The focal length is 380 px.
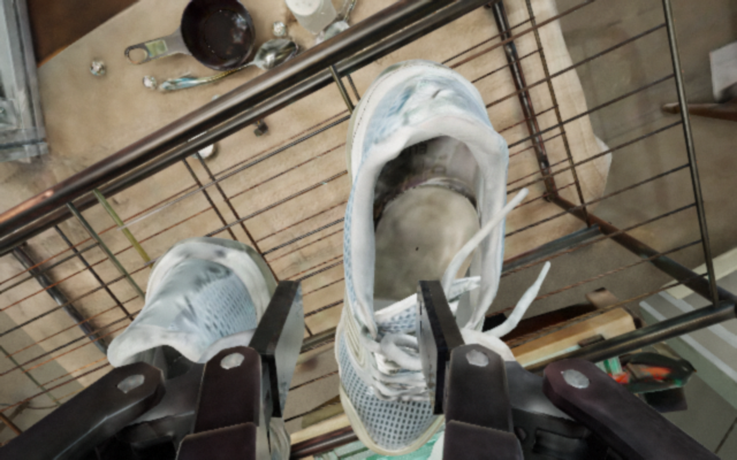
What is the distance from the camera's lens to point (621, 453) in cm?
6.4

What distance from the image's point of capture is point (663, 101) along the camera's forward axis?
1.274 m

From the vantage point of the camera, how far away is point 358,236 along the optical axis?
0.173 m

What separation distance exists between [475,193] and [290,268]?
45.8cm

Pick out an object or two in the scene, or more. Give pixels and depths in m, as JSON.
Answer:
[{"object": "white shoe", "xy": [502, 328], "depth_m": 0.167}, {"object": "metal spoon", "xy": [270, 50], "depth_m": 0.504}, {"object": "dark wire rack", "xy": [206, 120], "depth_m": 0.233}, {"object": "dark measuring scoop", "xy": [226, 30], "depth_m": 0.495}, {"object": "translucent container", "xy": [314, 24], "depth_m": 0.439}]

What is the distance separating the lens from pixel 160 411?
0.251 ft

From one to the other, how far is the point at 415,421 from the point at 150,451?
0.701ft

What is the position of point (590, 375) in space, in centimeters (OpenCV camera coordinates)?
(4.6, 3.0, 7.7)

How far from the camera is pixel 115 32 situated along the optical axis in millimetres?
501

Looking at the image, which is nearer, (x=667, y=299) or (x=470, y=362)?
(x=470, y=362)

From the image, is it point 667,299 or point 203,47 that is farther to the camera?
point 667,299

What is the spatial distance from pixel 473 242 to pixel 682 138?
1.593 metres

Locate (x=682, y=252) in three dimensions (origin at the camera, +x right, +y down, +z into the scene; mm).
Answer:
(1234, 88, 1477)

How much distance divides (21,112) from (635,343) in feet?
2.450

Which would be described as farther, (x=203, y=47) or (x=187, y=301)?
(x=203, y=47)

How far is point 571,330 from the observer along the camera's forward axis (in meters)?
0.596

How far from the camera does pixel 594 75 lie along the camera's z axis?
1241mm

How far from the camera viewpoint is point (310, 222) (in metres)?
0.597
